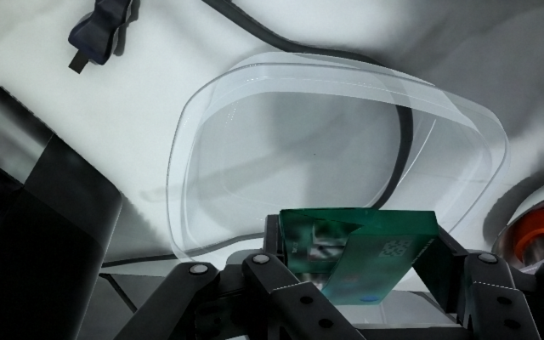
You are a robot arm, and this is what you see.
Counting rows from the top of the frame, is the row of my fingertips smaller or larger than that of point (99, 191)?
larger
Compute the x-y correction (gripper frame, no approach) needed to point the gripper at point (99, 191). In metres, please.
left by 0.144 m; down by 0.014 m
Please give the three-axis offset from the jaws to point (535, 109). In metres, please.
right by 0.124 m; up by 0.042 m; forward by 0.076 m
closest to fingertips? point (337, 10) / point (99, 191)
point (337, 10)
